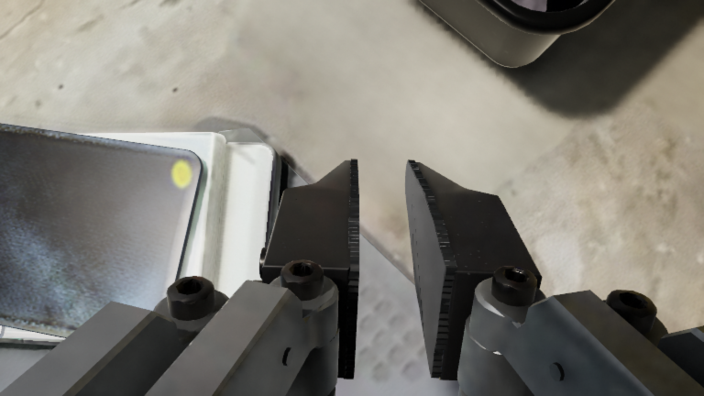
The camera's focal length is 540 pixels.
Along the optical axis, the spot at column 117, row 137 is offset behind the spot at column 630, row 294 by 147 millimetres.
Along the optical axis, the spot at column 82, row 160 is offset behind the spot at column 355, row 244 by 125 millimetres.
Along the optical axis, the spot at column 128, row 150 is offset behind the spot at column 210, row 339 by 156 millimetres.
